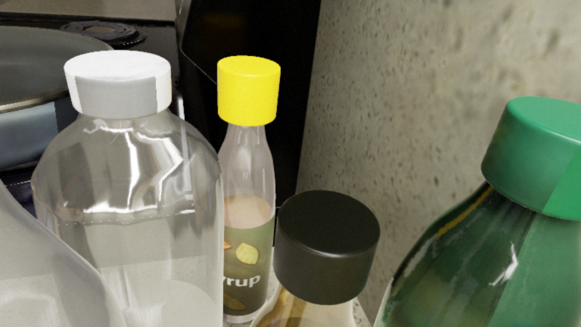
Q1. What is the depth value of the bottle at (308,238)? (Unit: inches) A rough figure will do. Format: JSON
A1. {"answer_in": 4}

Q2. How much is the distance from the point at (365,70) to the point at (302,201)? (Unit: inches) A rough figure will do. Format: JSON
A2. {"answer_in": 8}

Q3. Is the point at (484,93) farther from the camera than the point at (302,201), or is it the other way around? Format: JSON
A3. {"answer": "point at (484,93)"}

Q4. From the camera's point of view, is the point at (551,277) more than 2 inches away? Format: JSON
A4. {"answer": true}

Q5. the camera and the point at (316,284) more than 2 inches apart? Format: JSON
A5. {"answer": true}

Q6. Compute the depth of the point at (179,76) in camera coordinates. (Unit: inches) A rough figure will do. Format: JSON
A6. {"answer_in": 25}

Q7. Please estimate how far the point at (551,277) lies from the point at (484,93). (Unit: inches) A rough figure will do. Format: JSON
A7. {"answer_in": 4}

